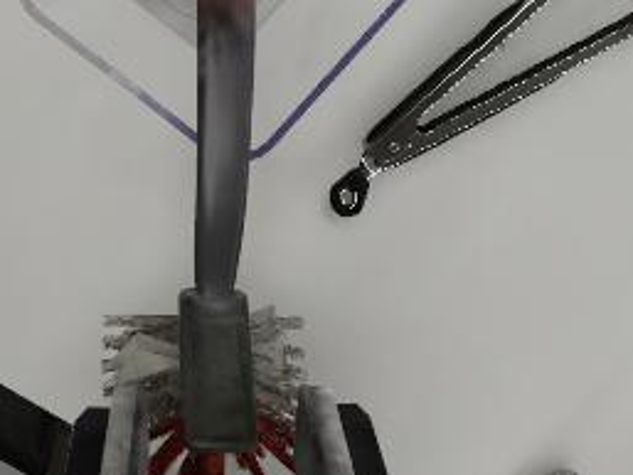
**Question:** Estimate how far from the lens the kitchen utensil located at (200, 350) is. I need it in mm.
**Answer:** 222 mm

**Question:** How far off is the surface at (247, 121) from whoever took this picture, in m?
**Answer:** 0.230 m

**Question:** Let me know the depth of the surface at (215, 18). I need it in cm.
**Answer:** 22.6 cm

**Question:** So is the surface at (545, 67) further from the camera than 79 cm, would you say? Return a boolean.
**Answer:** false

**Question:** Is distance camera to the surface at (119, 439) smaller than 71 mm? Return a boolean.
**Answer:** false

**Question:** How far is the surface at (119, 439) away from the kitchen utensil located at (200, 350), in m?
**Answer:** 0.105 m

